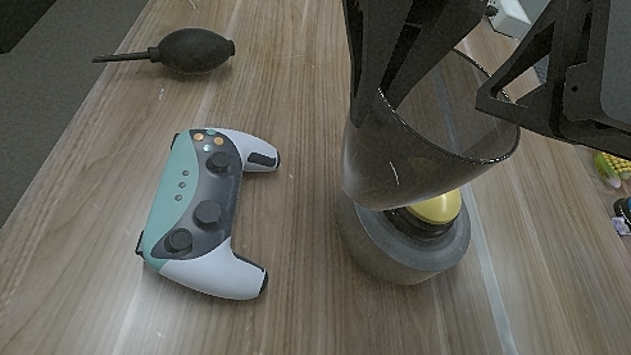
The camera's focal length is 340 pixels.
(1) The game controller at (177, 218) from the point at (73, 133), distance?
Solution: Roughly 15.5 cm in a straight line.
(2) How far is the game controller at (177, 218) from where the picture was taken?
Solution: 28.3 cm, roughly.
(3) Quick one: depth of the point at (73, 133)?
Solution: Somewhere near 33.9 cm.
